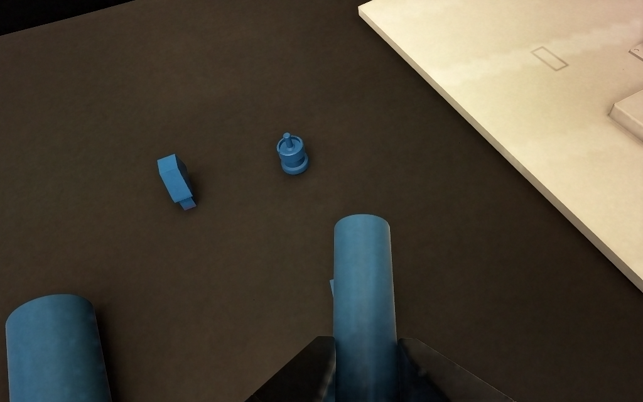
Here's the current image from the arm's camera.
the small blue block at (175, 166) depth - 0.229 meters.
point (470, 172) depth - 0.232 meters.
point (351, 171) depth - 0.245 meters.
point (523, 52) depth - 0.265 meters.
point (421, 311) depth - 0.195 meters.
point (124, 95) depth - 0.313 meters.
